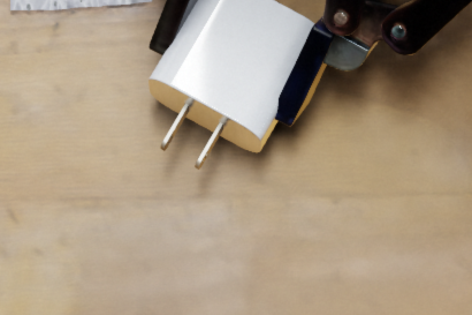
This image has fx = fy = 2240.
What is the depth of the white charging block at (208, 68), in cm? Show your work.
Real size ≈ 4.0 cm
Edge pixels: (168, 47), (277, 106)
Apparent size = sqrt((277 - 168)^2 + (106 - 47)^2) = 124 px
Distance = focal length * real size / apparent size = 2240 * 4.0 / 124 = 72.3 cm
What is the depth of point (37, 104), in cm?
73.7
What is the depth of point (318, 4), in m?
0.754
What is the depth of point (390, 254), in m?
0.730
